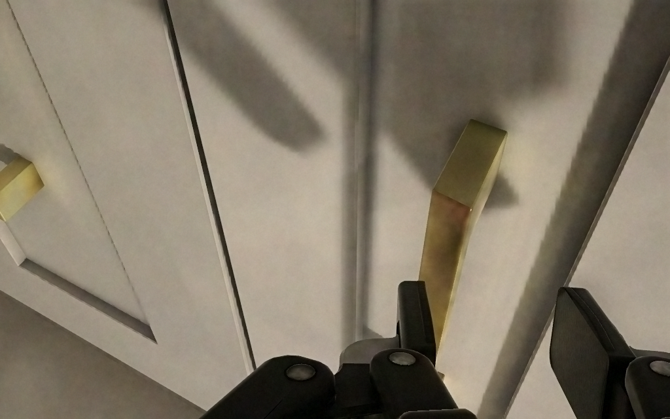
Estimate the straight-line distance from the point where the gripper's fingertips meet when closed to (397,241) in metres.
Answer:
0.05

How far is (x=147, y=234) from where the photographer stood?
11.68 inches

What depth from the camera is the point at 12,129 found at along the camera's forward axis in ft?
1.03

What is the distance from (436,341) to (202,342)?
0.20 meters

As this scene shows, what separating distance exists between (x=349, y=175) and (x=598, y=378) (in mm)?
86

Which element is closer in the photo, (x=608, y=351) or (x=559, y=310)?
(x=608, y=351)

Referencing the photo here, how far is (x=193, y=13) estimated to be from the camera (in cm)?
17.4

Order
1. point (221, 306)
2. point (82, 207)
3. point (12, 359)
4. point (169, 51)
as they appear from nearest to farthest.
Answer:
point (169, 51), point (221, 306), point (82, 207), point (12, 359)

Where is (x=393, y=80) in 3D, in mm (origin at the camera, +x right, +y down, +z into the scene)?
(15, -32, 164)

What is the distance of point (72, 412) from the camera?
21.48 inches

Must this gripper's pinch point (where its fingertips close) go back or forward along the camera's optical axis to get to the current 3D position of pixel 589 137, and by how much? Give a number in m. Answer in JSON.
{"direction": "back", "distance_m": 0.019}

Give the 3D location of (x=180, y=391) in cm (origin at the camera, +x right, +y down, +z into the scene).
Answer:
(-10.5, 12.4, 44.8)

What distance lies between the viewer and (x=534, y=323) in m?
0.20

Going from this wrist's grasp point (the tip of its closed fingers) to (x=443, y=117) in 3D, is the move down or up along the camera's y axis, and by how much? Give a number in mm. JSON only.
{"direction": "up", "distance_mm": 50}

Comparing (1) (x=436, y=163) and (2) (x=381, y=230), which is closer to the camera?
(1) (x=436, y=163)

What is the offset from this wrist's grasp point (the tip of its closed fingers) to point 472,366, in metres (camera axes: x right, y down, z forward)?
(0.014, 0.031, 0.077)

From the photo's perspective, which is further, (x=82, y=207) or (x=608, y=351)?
(x=82, y=207)

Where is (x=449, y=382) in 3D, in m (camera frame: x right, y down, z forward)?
(0.045, 0.069, 0.260)

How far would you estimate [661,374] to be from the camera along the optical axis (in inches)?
4.51

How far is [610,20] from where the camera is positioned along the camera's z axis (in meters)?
0.12

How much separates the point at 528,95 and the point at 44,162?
9.99 inches

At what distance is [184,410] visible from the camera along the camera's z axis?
21.46 inches

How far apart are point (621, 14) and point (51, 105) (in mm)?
232

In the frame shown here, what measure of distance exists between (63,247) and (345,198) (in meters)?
0.26

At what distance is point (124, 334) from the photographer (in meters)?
0.42

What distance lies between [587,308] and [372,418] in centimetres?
6.2

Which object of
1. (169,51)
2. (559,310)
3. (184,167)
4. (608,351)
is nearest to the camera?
(608,351)
